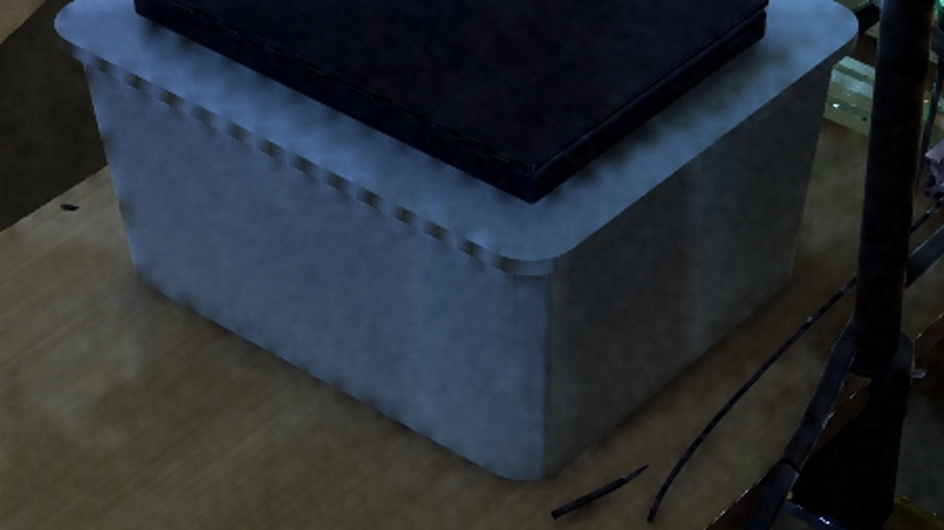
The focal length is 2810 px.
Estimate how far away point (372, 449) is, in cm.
194.5
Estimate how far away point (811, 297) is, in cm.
209.1
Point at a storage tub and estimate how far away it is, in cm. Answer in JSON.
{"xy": [498, 359], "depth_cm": 184.6}
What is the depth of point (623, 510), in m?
1.904
